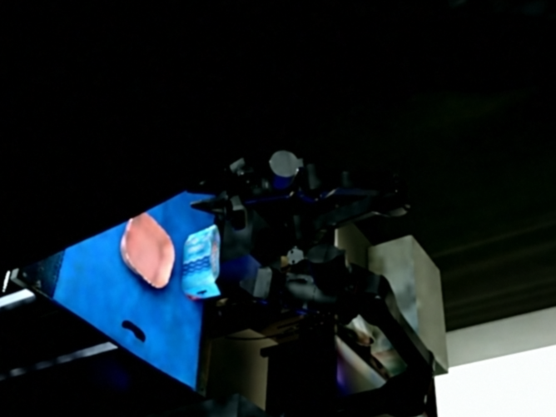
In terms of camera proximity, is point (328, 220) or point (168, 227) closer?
point (168, 227)

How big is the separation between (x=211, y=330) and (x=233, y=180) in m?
0.324

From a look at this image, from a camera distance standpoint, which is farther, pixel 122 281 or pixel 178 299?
pixel 178 299

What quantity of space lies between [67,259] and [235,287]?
2.391 ft

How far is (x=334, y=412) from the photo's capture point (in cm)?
152.1

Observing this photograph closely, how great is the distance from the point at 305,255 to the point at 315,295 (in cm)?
8.4

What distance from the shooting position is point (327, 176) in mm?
1593

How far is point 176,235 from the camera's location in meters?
1.608

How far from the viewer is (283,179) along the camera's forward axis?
1.496 meters

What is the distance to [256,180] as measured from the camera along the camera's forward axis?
1.547 meters

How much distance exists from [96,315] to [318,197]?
0.513 meters

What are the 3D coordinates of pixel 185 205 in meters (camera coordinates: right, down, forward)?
(-0.201, -0.007, 1.675)

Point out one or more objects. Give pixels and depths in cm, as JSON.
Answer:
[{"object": "blue packet", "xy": [200, 270], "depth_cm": 156.3}, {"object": "pink dish", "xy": [144, 246], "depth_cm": 150.2}]

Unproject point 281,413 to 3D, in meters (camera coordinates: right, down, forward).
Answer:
(0.008, 0.434, 1.628)

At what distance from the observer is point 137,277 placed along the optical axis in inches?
57.36

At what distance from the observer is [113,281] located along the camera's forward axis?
139.6 centimetres

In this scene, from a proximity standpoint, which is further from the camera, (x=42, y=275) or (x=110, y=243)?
(x=110, y=243)

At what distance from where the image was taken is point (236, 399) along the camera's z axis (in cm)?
163.7
